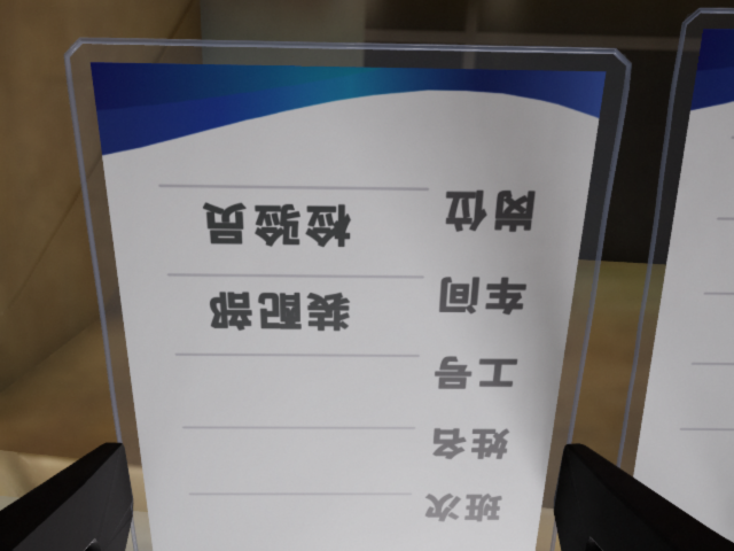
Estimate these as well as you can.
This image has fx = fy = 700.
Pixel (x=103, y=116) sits 8.9 cm from the camera.
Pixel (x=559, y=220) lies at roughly 9.6 cm from the camera.
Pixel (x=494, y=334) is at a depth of 10.2 cm.
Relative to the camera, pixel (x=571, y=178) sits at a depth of 9.3 cm.
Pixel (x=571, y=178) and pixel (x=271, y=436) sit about 5.9 cm from each other.
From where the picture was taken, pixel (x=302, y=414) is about 10.7 cm away.
